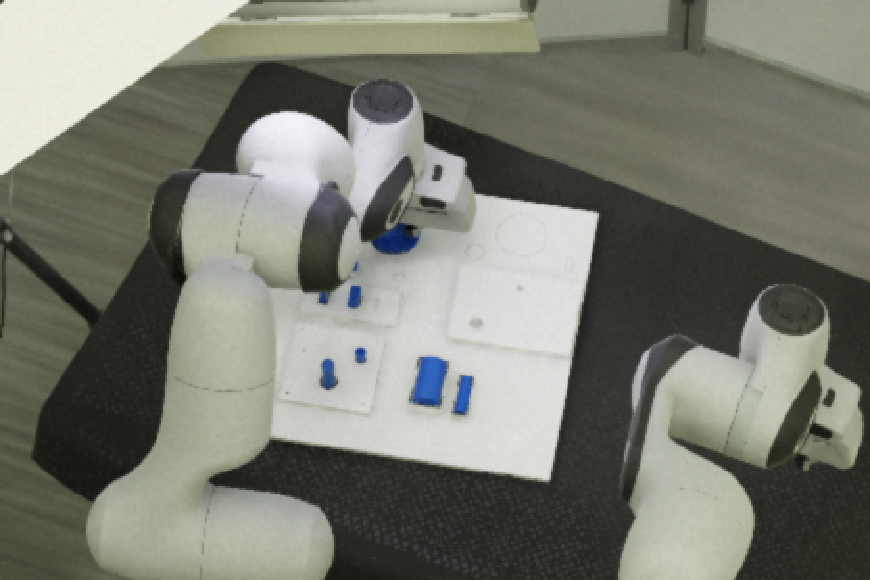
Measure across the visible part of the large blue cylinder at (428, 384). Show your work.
True size ≈ 6.0 cm
Endpoints: (425, 405), (434, 357)
Apparent size = √((434 − 425)² + (405 − 357)²) = 49 px
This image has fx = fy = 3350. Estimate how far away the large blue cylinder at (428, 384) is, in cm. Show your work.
Distance = focal length × true size ÷ apparent size = 3350 × 6.0 ÷ 49 = 410.2 cm
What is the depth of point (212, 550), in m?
3.448
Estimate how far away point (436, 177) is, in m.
3.911
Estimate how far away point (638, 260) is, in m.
4.105
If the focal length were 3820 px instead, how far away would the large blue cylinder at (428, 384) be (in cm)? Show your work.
Distance = focal length × true size ÷ apparent size = 3820 × 6.0 ÷ 49 = 467.8 cm
